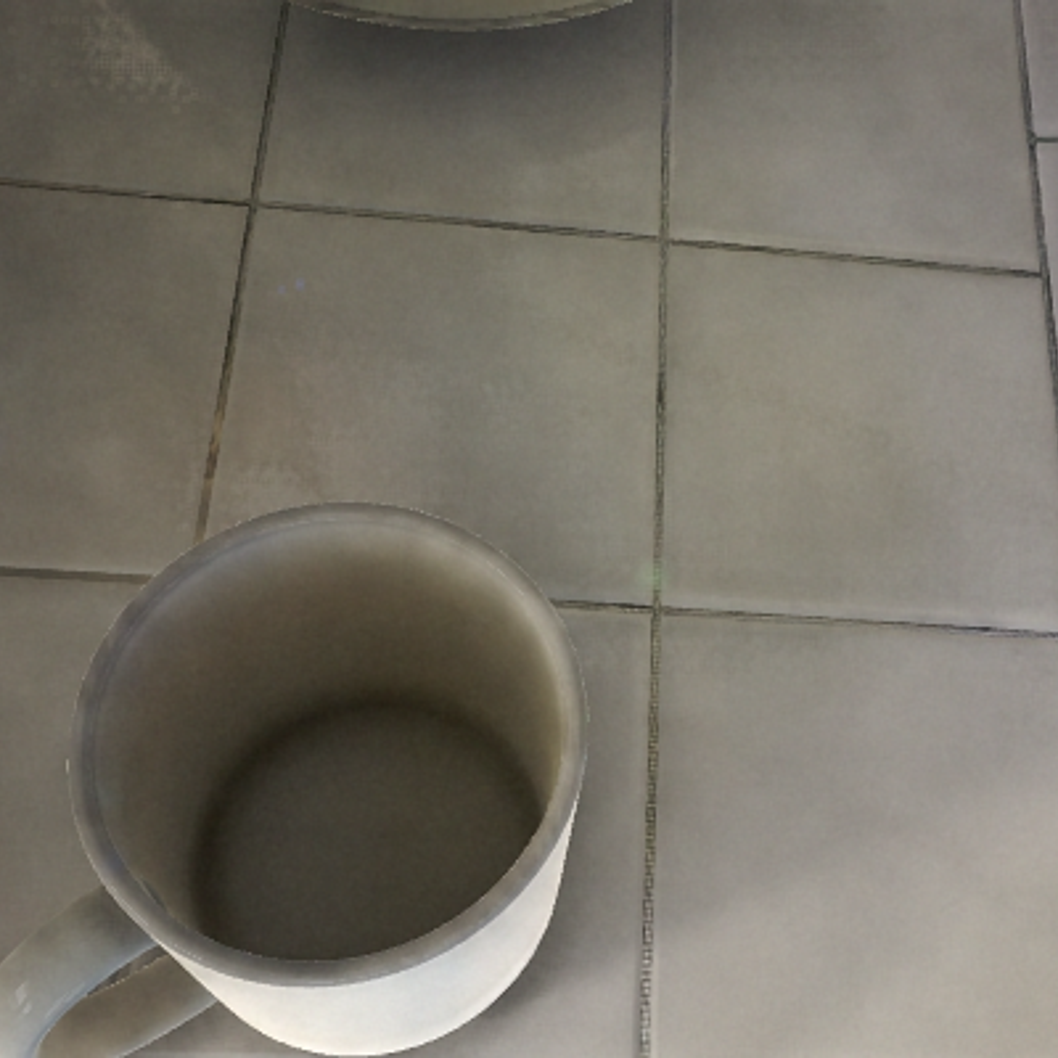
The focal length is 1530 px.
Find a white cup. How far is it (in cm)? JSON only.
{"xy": [263, 736], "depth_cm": 33.9}
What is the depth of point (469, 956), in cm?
25.8
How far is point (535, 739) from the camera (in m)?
0.32
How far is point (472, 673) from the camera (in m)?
0.32
